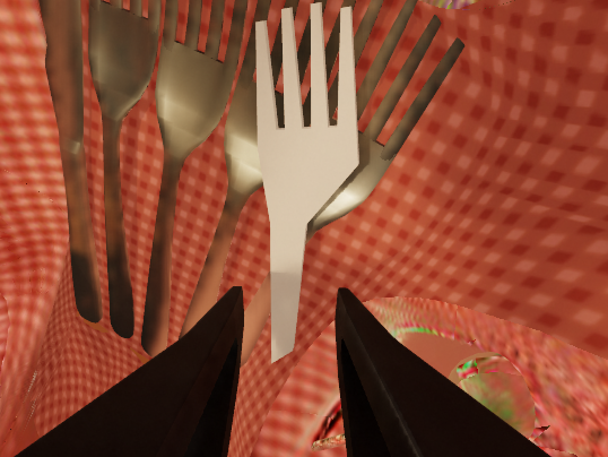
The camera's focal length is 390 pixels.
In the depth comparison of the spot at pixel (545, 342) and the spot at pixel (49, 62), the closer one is the spot at pixel (545, 342).
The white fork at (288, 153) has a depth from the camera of 3.9 inches.
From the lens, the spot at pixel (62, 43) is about 4.6 inches away.
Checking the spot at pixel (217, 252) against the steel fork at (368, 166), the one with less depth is the steel fork at (368, 166).
